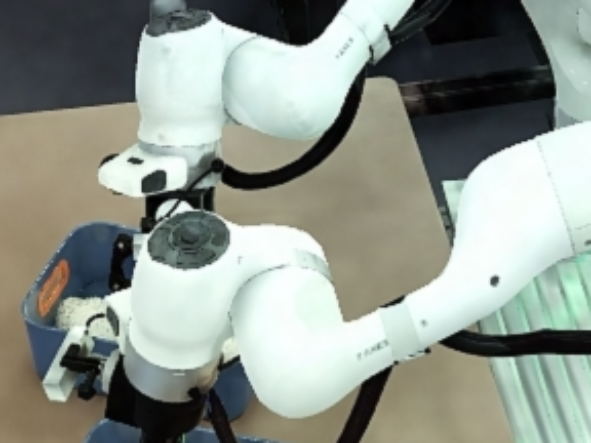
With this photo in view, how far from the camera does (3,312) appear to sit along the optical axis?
280.5 centimetres

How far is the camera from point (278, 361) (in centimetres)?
198.9

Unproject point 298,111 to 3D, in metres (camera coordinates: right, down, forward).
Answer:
(0.003, -0.113, 2.387)

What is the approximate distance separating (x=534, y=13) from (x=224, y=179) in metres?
0.645

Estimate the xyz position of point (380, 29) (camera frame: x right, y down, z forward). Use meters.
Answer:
(0.090, -0.202, 2.449)

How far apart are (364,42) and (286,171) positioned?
0.164 m

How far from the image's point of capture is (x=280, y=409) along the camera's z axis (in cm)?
201.4

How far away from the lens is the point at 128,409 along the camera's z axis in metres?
2.154

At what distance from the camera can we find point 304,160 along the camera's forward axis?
8.152ft

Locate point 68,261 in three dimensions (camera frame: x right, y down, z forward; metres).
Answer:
(-0.270, 0.048, 2.772)

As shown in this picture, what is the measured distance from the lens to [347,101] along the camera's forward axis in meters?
2.472

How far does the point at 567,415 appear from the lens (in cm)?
286.0

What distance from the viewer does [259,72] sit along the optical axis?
2.406 m

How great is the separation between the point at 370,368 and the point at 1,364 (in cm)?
82.6

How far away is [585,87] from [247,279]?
1.025 metres

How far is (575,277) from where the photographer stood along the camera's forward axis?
3.064 m
